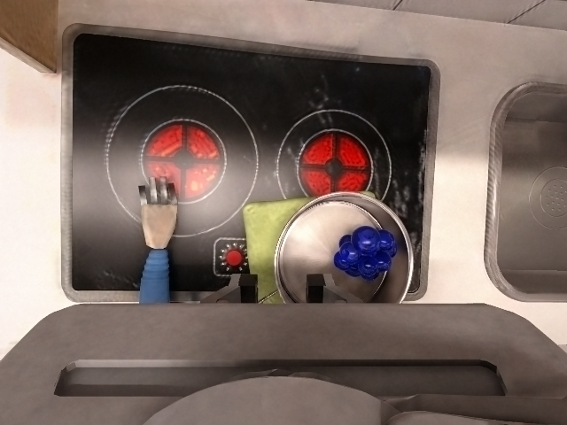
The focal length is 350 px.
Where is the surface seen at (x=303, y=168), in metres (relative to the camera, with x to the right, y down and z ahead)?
(0.015, -0.034, 0.269)

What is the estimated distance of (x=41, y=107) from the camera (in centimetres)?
24.5

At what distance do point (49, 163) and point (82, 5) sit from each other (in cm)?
11.4

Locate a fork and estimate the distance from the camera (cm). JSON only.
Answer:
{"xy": [159, 220], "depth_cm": 25.2}

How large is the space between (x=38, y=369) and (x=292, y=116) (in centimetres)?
21.5

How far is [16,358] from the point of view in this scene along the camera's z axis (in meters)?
0.12

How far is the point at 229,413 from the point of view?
6.9 cm

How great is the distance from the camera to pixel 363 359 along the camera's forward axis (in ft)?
0.39

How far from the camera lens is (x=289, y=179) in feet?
0.88

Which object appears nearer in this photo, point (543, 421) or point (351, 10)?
point (543, 421)

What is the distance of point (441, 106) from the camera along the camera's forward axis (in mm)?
286

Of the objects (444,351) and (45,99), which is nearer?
(444,351)

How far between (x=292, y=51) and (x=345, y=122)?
0.07 meters

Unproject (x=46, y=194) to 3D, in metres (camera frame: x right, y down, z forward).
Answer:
(-0.169, -0.013, 0.249)

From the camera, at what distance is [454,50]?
0.934ft

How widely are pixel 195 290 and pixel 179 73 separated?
161 mm

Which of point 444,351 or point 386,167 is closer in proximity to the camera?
point 444,351

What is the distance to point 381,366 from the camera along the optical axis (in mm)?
120
